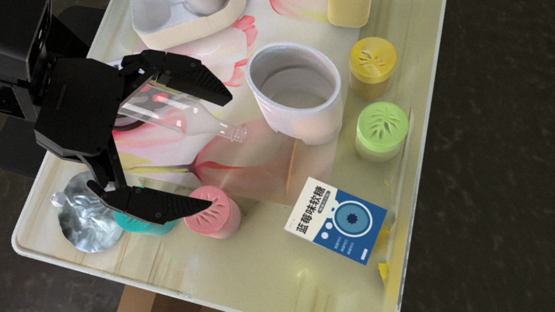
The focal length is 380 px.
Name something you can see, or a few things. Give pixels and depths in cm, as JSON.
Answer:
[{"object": "clear bottle", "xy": [177, 116], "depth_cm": 56.5}, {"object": "white container", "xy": [269, 73], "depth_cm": 55.3}]

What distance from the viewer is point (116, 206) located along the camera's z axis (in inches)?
12.86

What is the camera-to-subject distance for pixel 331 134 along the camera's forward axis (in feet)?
1.820

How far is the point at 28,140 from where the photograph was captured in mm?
1121

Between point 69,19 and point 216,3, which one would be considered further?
point 69,19

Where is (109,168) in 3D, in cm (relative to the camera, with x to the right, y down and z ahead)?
(-14.9, 1.1, 33.8)

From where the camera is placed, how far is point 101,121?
318 mm

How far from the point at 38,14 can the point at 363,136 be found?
372 millimetres

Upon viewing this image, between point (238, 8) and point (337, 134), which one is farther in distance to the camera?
point (238, 8)

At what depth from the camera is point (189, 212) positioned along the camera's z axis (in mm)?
356

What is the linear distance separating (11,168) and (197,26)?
824 mm

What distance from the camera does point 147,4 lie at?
27.66 inches

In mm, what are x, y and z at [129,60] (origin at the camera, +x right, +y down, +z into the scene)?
(-139, -89, 360)

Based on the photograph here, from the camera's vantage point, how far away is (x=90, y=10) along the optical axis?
4.046 ft

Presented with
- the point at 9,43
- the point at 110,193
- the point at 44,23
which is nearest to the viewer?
the point at 9,43

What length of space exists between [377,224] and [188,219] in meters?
0.239

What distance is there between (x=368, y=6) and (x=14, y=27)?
0.491 metres

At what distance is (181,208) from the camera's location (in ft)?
1.158
